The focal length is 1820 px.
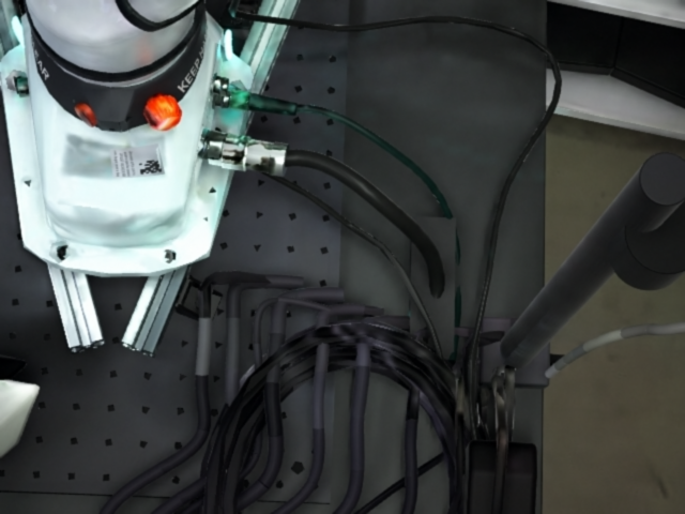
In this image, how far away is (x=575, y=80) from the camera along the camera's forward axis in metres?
2.341

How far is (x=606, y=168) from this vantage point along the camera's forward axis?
246.3cm

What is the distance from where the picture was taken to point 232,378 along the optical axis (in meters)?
1.332

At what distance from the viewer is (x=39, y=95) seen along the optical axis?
49.19 inches

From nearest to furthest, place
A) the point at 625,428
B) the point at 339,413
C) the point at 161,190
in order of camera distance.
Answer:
1. the point at 161,190
2. the point at 339,413
3. the point at 625,428

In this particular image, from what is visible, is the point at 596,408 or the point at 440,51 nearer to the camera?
the point at 440,51

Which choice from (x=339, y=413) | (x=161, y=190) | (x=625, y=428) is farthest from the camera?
(x=625, y=428)

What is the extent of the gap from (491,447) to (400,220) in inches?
6.88

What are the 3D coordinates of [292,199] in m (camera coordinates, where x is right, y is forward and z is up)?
(-0.038, 1.377, 0.043)

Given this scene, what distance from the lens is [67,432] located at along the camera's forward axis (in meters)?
1.328

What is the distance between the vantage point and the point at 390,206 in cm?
128.3

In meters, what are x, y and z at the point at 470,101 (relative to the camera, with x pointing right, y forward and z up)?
(0.099, 1.412, 0.121)

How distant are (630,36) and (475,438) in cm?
111.9

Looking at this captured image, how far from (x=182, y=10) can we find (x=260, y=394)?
347 mm

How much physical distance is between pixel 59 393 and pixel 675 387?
124.9 centimetres

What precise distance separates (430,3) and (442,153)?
0.122m

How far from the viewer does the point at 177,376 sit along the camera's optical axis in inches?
52.84

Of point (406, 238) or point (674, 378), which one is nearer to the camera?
point (406, 238)

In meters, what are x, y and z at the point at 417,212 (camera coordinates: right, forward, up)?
(0.058, 1.390, 0.034)

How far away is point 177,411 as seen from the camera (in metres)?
1.336

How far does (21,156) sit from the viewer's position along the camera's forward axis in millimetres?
1321

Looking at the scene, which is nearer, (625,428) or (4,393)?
(4,393)

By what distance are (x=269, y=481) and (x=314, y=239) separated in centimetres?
18.7
